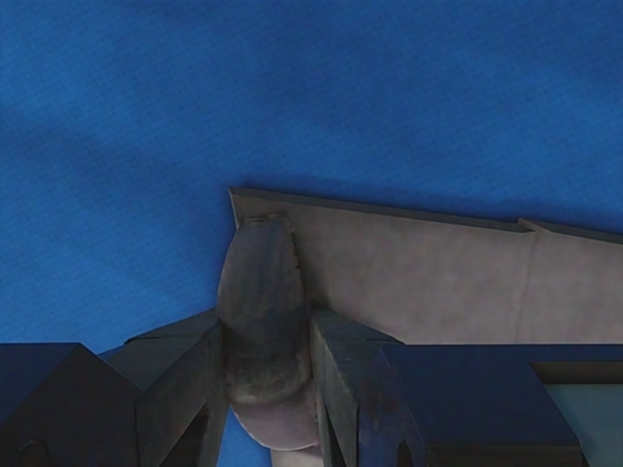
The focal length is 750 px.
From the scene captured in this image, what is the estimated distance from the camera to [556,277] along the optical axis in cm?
13.3

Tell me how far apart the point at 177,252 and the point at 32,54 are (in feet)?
0.159

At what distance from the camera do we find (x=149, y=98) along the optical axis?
5.73 inches

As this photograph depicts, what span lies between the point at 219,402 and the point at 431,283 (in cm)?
4.4

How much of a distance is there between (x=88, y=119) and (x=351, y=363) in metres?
0.080

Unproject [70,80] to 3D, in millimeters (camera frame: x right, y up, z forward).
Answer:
(-48, 30, 148)

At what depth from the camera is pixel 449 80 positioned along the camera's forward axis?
0.135 m

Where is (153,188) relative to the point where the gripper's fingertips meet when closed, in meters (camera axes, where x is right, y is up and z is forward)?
(-0.024, 0.030, 0.004)

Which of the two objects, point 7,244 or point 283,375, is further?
point 7,244

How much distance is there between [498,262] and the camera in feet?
0.442

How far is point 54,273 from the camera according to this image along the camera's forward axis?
157 mm

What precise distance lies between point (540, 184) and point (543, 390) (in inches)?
3.23

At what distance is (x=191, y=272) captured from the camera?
151mm

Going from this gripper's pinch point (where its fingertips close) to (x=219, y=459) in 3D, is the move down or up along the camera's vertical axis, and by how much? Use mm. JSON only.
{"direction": "down", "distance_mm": 27}

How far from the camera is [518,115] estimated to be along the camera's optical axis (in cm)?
13.4

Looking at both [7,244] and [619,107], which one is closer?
[619,107]

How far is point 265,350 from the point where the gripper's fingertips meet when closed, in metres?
0.018

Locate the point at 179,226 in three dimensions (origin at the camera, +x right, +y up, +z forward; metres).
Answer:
(-0.026, 0.001, 0.150)

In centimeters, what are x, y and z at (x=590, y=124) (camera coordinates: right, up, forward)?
(4.9, 1.9, 13.2)

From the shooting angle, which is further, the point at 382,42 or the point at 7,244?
the point at 7,244

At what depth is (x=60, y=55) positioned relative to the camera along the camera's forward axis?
0.483 ft

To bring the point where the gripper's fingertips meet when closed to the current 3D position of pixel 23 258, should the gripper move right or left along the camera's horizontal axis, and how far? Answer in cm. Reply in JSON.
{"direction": "left", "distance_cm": 5.3}

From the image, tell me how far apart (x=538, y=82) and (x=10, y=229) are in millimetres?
109

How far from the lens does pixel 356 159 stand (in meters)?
0.141

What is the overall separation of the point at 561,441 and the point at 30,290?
131mm
